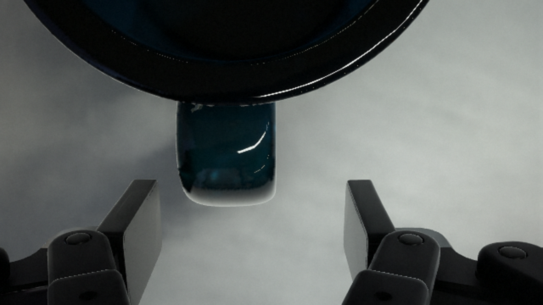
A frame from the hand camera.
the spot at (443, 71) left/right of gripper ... Right
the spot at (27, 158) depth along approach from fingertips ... 6 cm
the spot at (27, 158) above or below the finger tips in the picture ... Above
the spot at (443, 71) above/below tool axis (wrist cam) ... Up: 3 cm
